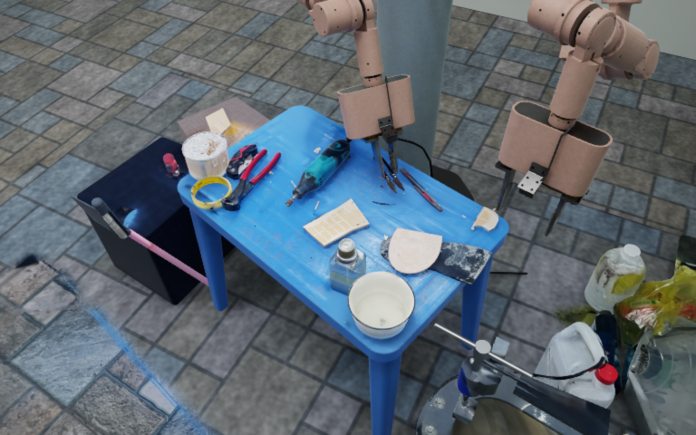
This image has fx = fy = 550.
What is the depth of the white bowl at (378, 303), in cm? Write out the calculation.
True size ≈ 11.9 cm
Opposite edges: (367, 273), (397, 333)
Size in pixels = √((397 - 367)² + (333 - 273)²) = 67 px
Distance = focal length × true size / size in pixels = 550 × 11.9 / 67 = 97.7 cm
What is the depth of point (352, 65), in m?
2.447
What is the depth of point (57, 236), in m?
1.812
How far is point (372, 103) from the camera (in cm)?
109.2
